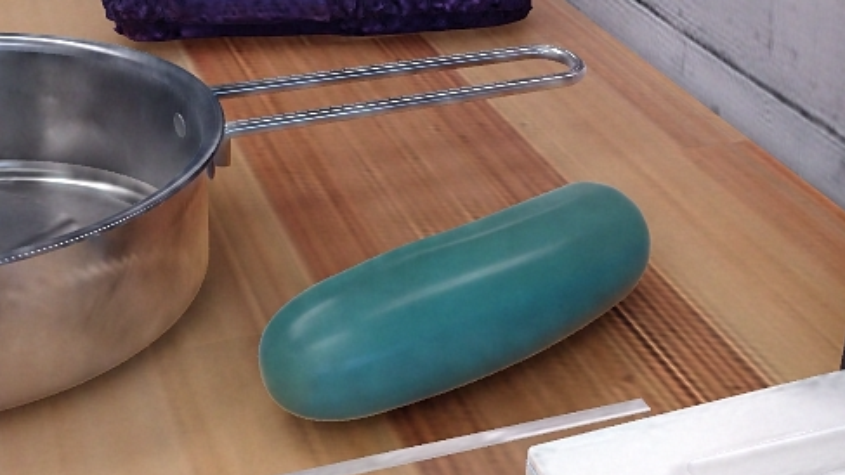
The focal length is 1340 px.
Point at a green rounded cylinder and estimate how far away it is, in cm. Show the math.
Position in the image: (557, 240)
Endpoints: (429, 235), (483, 377)
Span in pixels = √((483 − 429)² + (377 − 235)²) = 152 px
Actual span ≈ 2.3 cm
Distance = focal length × actual span ÷ span in pixels = 1340 × 2.3 ÷ 152 = 20.3 cm
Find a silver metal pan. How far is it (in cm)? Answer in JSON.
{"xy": [56, 285], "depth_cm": 19.5}
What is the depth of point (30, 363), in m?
0.198
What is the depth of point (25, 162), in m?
0.270
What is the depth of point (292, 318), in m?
0.193
